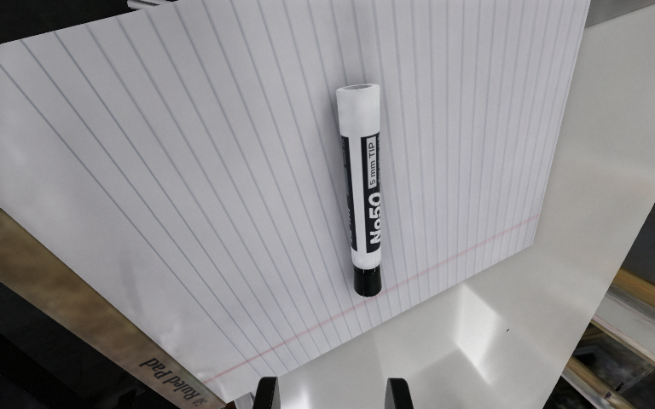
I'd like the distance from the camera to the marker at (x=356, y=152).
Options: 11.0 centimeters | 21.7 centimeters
11.0 centimeters
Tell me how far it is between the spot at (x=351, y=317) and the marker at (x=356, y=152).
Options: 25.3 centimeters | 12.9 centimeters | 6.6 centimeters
12.9 centimeters
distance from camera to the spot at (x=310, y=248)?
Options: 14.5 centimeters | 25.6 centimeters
14.5 centimeters
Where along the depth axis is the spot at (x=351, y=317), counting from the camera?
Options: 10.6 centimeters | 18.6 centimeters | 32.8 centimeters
18.6 centimeters
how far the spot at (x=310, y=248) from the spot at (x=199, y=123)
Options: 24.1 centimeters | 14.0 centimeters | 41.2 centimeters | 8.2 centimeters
8.2 centimeters
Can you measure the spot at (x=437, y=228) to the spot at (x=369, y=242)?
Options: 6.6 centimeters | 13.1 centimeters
6.6 centimeters
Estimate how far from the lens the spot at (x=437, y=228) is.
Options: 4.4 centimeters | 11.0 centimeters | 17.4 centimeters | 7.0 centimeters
17.4 centimeters
